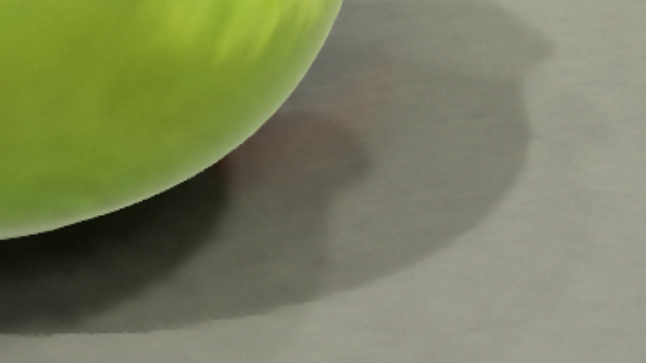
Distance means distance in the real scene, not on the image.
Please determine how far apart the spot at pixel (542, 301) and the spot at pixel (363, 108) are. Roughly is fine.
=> 0.10 m
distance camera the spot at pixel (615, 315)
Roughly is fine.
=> 0.94 m
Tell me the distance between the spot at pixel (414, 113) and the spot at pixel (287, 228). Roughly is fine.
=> 0.06 m
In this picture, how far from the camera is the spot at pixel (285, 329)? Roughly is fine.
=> 0.94 m
